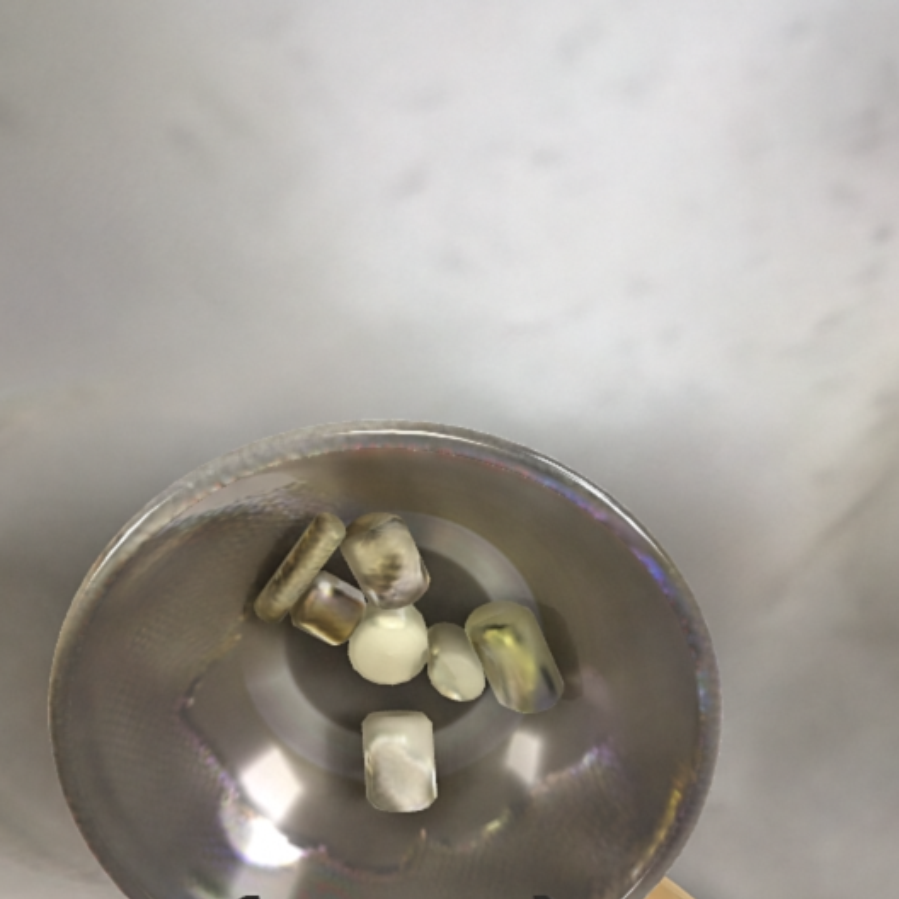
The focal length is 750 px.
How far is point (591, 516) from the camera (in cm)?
15.0
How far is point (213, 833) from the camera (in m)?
0.194
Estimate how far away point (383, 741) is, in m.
0.200
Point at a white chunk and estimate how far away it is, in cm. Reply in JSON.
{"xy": [411, 775], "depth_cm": 20.0}
